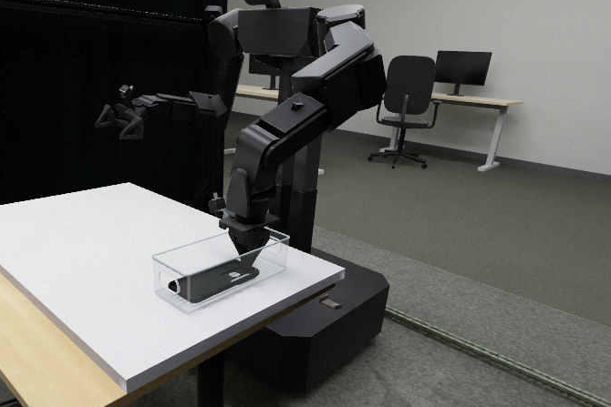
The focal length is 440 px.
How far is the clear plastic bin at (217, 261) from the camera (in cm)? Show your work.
Real size ≈ 26.0 cm
Edges: (155, 288), (287, 247)
Size in the image = √((287 - 155)² + (288 - 247)²) = 138 px
Distance = focal length × real size / size in the image = 440 × 26.0 / 138 = 82.9 cm
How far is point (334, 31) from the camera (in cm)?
100.8
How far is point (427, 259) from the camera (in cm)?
249.3
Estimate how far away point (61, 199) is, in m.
1.193
